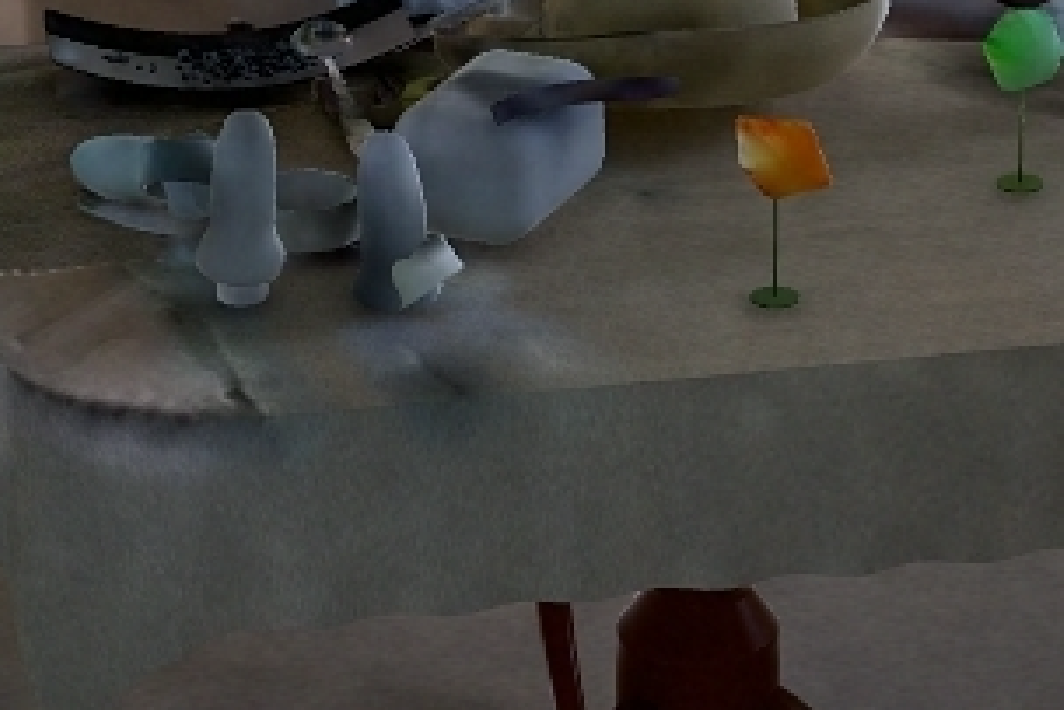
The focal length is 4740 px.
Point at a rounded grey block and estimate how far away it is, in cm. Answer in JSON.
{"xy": [502, 124], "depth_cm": 306.9}
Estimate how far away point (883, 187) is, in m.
3.20
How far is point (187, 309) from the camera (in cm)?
302.2
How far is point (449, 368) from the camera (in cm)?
294.0
